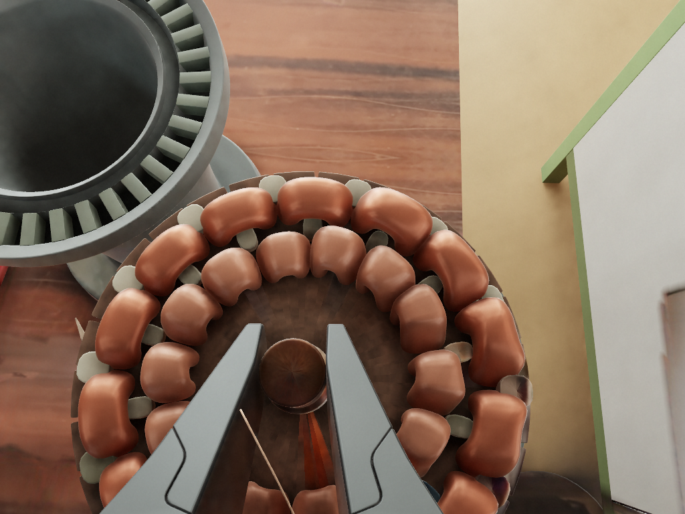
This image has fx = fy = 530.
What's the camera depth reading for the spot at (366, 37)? 43.7cm.
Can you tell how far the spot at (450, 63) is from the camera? 43.1cm.
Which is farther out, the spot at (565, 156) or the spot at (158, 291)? The spot at (565, 156).
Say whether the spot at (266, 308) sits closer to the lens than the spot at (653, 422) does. Yes.
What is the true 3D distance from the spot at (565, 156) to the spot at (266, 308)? 107.6cm.
